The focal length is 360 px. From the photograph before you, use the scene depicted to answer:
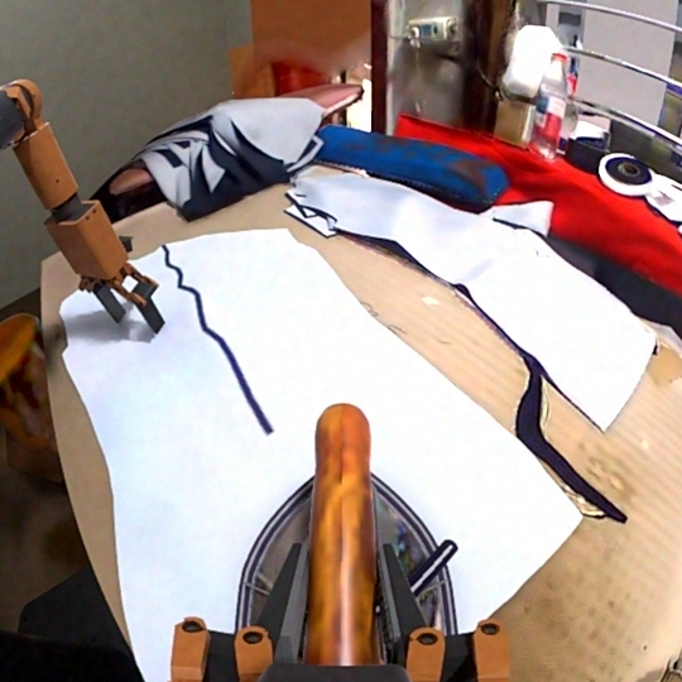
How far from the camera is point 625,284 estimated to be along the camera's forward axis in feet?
1.524

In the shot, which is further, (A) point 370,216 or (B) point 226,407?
(A) point 370,216

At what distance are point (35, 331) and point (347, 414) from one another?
3.641 ft

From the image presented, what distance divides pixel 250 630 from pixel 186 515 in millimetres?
229

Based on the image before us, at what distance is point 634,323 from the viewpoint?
1.391 feet

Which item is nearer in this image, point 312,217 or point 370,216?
point 370,216

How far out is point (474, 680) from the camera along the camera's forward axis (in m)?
0.068

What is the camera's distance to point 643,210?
420mm

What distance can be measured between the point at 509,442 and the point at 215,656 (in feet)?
1.026

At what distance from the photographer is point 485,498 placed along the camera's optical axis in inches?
10.83

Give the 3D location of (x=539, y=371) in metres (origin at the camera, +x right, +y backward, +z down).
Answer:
(0.230, -0.370, 0.036)

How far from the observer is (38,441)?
2.756ft

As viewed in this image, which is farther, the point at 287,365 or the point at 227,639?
the point at 287,365

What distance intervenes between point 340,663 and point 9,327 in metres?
1.293

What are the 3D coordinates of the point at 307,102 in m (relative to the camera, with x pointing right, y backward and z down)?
(-0.089, -0.789, -0.617)

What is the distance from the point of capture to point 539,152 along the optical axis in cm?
54.8

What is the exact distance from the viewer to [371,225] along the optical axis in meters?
0.562
